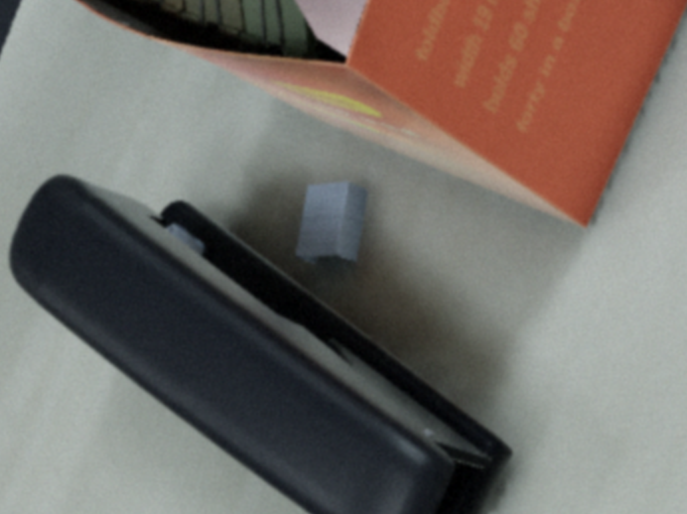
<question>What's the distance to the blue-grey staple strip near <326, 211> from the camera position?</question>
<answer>37.6 centimetres</answer>
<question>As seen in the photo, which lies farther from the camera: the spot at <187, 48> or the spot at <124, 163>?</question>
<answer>the spot at <124, 163></answer>
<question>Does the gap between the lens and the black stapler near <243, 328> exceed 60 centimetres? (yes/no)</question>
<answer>no</answer>
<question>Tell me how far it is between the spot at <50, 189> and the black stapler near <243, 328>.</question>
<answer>6.9 centimetres</answer>
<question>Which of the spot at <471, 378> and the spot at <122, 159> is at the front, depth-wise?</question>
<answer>the spot at <471, 378></answer>
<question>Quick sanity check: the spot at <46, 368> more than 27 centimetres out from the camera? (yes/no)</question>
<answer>yes</answer>
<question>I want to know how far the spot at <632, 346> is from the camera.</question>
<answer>31.6 centimetres</answer>
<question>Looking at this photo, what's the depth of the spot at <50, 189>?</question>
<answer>37.6 centimetres</answer>
